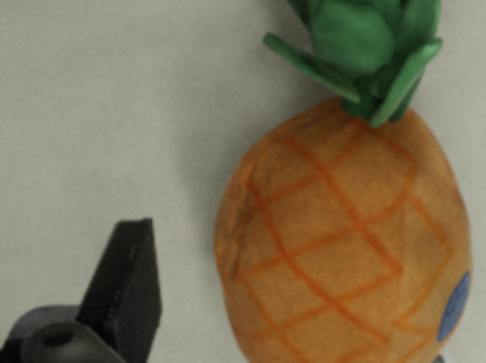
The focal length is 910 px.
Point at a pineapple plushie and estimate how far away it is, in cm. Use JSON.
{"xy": [351, 170], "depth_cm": 25.2}
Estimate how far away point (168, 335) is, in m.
0.36
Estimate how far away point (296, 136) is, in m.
0.26
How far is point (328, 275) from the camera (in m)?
0.26
